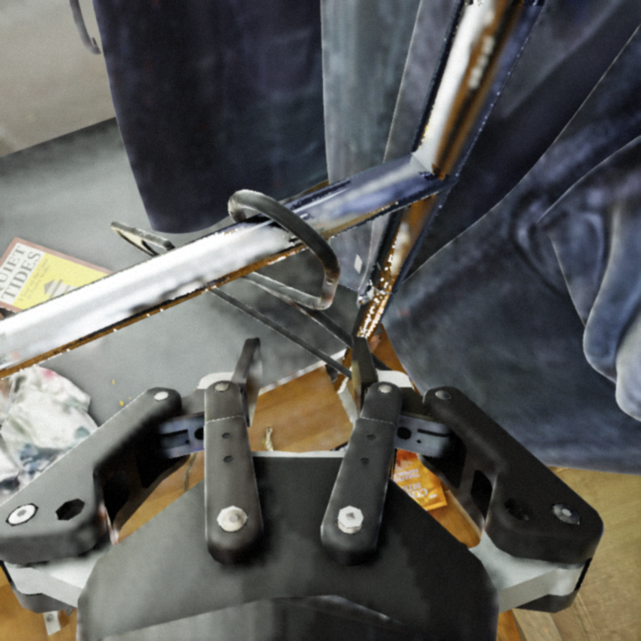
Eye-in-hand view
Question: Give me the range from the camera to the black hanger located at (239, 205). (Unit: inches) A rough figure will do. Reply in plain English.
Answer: 6 inches or so.

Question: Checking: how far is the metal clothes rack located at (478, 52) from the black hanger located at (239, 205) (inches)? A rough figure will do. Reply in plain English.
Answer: It's about 4 inches.

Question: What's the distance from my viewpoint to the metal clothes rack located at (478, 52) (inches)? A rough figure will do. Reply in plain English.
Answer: Close to 4 inches.

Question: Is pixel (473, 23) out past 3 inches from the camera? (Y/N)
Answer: Y

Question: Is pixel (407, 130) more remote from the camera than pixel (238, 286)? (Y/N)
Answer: N

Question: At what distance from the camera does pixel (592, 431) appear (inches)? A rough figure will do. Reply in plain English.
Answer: Depth: 8 inches.

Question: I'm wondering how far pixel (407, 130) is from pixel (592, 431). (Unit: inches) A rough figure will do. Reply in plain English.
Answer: Looks like 7 inches.

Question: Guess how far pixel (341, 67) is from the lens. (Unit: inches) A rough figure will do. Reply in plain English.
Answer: Depth: 9 inches.

